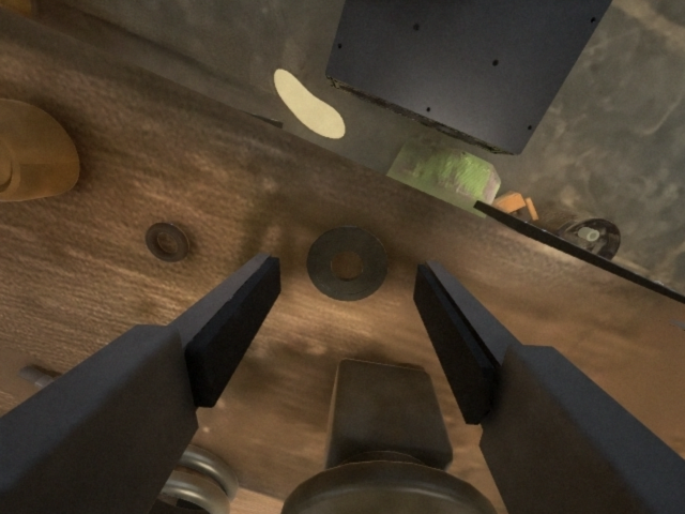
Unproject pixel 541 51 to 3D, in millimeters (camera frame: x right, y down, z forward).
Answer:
(421, -434, 560)

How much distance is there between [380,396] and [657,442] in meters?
0.076

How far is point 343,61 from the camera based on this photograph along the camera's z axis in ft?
1.927

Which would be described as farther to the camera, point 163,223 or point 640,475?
point 163,223

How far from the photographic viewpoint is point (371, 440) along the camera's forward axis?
7.8cm

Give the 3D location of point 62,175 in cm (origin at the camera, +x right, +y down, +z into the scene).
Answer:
(-8.3, -2.4, 7.9)

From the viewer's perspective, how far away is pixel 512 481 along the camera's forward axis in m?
0.036

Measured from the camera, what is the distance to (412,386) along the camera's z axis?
98 mm

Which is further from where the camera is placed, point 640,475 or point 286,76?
point 286,76

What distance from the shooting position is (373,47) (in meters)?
0.574

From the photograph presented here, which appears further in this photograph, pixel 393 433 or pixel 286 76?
pixel 286 76

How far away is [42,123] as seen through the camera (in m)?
0.074

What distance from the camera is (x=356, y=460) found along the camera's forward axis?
7.6 cm

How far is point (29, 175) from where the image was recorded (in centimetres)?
7.1

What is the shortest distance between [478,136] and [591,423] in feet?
2.421

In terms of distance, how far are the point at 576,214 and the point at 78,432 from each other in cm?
123.3

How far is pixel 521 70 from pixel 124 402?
31.65 inches
